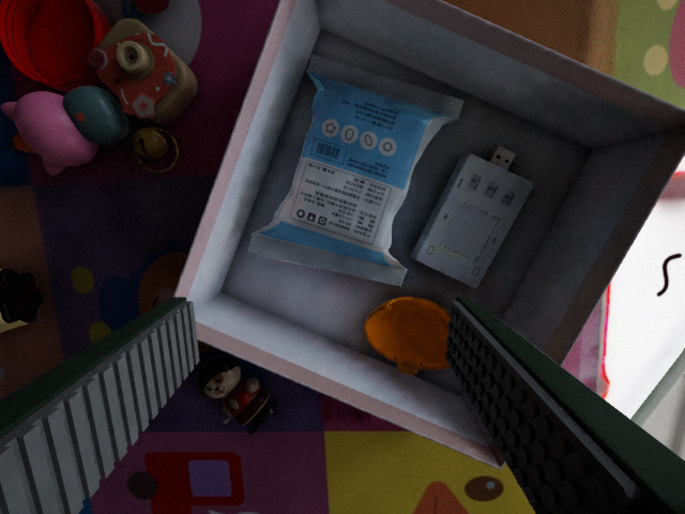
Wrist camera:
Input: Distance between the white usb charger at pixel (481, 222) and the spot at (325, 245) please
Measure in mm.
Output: 98 mm
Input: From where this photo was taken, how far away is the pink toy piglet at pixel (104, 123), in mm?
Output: 201 mm
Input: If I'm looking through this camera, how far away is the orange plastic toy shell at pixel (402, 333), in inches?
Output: 9.0 in
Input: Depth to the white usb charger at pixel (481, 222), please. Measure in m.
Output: 0.200 m
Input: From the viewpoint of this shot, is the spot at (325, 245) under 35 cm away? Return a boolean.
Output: true
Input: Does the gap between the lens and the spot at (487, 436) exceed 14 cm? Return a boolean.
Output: true
